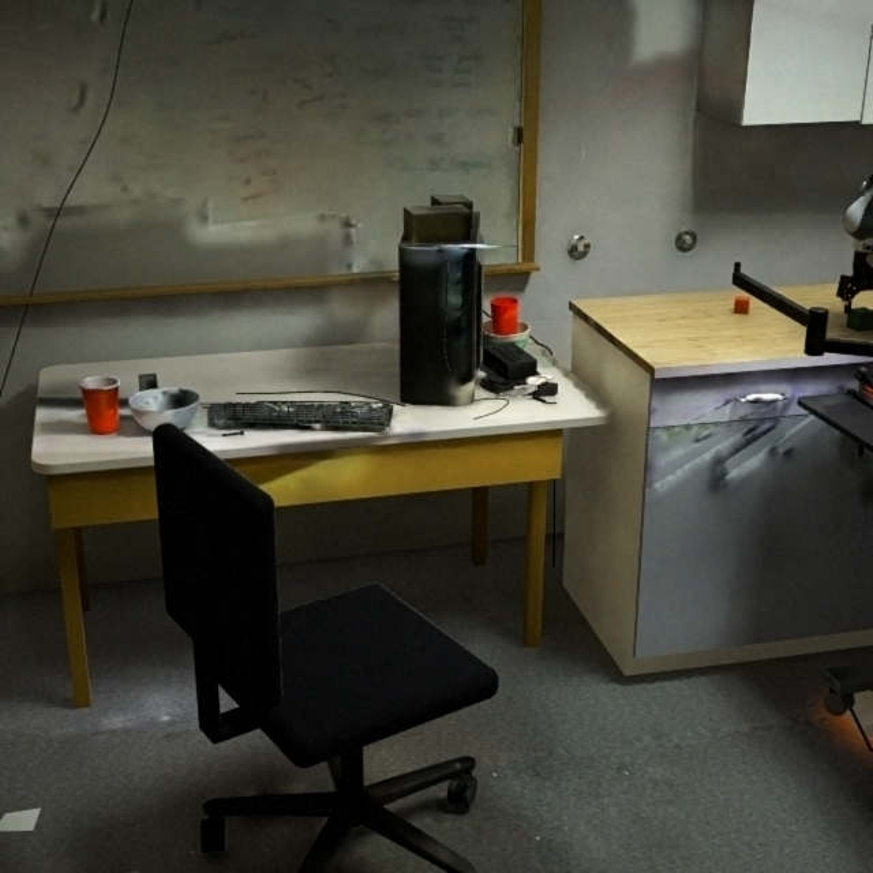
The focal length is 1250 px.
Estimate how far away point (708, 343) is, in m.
3.166
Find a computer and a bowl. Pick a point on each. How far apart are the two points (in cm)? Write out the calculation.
Computer: pixel (427, 272), depth ~ 310.7 cm
Bowl: pixel (146, 409), depth ~ 312.3 cm
Offset in the image plane ~ 78.3 cm
Depth offset = 312.3 - 310.7 = 1.6 cm
Distance = sqrt(offset in the image plane**2 + depth offset**2) = sqrt(78.3**2 + 1.6**2) = 78.3 cm
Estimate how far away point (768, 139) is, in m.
3.913
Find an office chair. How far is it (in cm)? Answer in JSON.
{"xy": [217, 540], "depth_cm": 220.6}
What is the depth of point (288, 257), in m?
3.639
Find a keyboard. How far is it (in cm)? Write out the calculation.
Pixel: (368, 420)
Edges: (211, 414), (391, 418)
Span in pixels = sqrt((391 - 211)**2 + (418 - 414)**2) = 180 px
Actual span ~ 45.2 cm
Depth = focal length * actual span / span in pixels = 1250 * 45.2 / 180 = 313.9 cm
